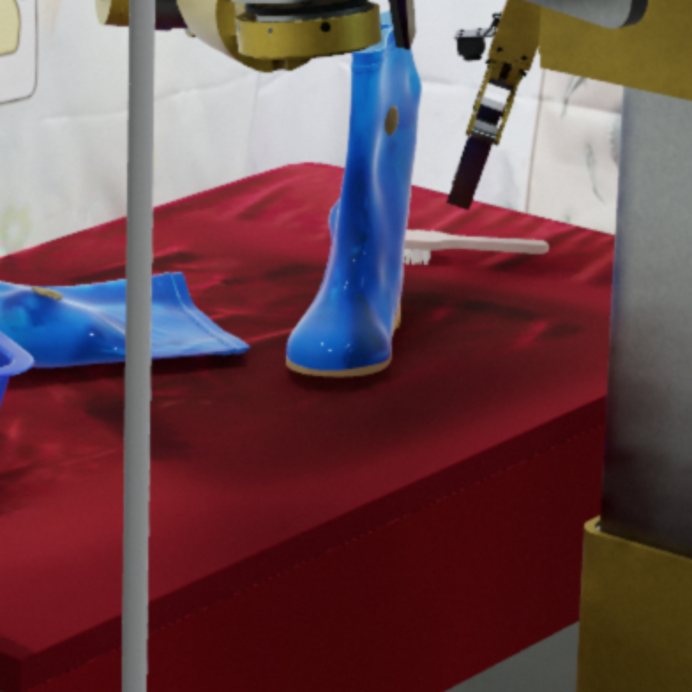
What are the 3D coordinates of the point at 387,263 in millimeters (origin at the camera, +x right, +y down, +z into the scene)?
(36, -70, 3308)

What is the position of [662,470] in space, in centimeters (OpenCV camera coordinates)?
(23.6, 9.3, 287.9)

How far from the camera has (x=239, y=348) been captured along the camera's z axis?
3.261 metres

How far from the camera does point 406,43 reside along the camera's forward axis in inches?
125.67

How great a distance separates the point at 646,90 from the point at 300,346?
1.937 ft

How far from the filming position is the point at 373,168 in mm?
3274

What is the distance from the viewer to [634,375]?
113.12 inches

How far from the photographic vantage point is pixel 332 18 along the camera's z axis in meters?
2.451

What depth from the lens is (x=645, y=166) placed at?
9.256 feet

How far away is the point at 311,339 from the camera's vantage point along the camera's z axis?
126.31 inches

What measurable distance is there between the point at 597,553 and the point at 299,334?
0.411 meters

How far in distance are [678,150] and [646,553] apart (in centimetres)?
31.2

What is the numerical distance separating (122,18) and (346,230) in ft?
1.779

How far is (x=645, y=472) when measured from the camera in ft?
9.479
